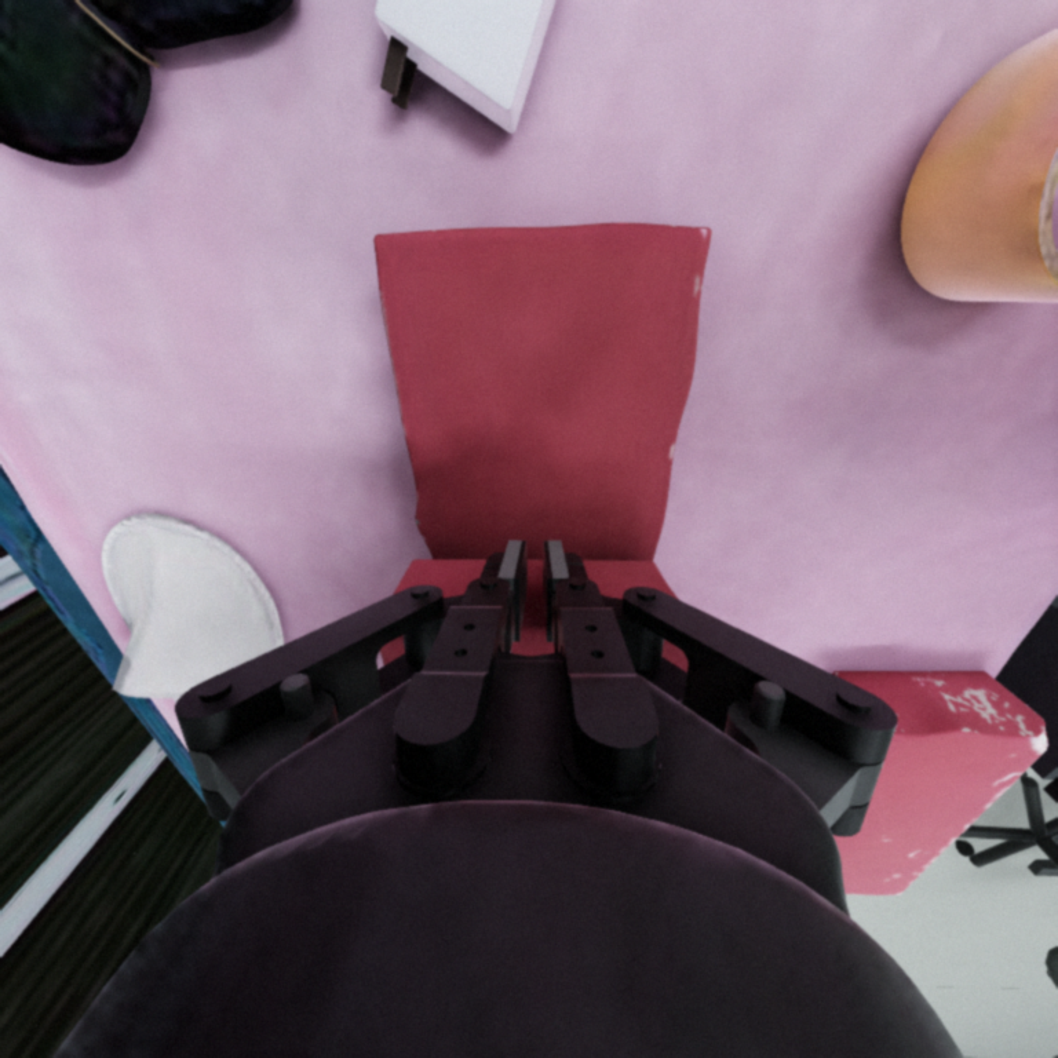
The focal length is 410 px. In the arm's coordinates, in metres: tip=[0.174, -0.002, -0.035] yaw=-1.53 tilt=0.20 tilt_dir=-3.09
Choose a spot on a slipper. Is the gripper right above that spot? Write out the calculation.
Slipper: at (177, 631)
Where the gripper would land: (535, 516)
Gap right in the image ≈ -0.242 m
Gap up in the image ≈ -0.105 m
Image right, in the arm's axes = (cos(yaw), sin(yaw)) = (cos(-1.53), sin(-1.53)) = (0.041, -0.999)
Image up, in the arm's axes = (-sin(yaw), cos(yaw)) = (0.999, 0.041)
Move = gap right × image right + gap up × image up = -0.242 × (0.041, -0.999) + (-0.105) × (0.999, 0.041) = (-0.115, 0.237) m
New position = tip + move = (0.174, -0.002) + (-0.115, 0.237) = (0.059, 0.235) m
Length of the move = √((-0.115)² + 0.237²) = 0.263 m
Lined up (within 0.02 m)? 0.263 ≥ 0.02, so no
